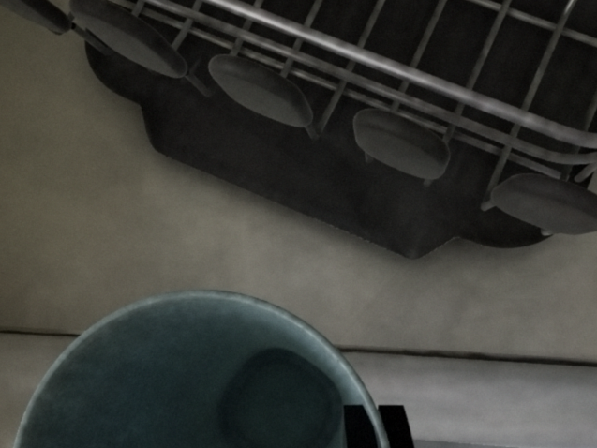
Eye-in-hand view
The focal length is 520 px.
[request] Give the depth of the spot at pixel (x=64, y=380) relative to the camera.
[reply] 0.128 m
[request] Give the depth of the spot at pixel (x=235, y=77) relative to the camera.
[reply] 0.193 m
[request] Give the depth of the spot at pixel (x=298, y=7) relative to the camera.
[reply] 0.325 m
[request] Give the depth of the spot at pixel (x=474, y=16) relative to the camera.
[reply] 0.313 m
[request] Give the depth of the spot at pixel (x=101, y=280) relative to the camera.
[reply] 0.323 m
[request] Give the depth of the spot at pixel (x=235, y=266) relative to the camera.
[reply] 0.317 m
